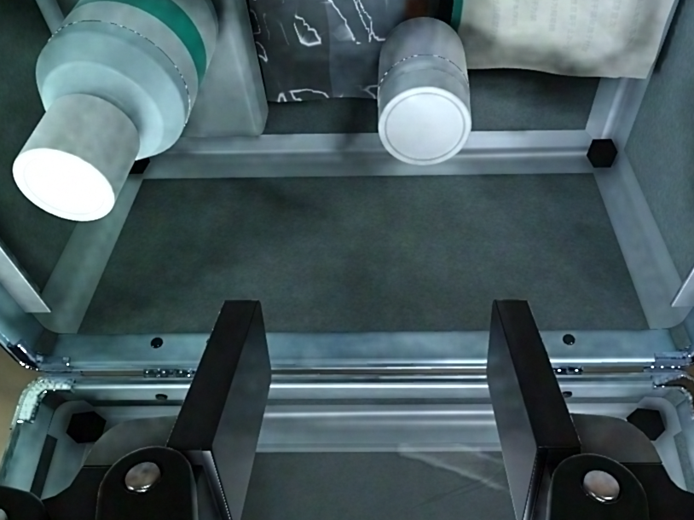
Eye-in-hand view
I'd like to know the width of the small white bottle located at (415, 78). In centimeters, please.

I'd say 3 cm.

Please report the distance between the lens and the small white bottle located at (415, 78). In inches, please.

Somewhere near 7 in.

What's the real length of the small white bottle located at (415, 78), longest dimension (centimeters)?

About 6 cm, I think.

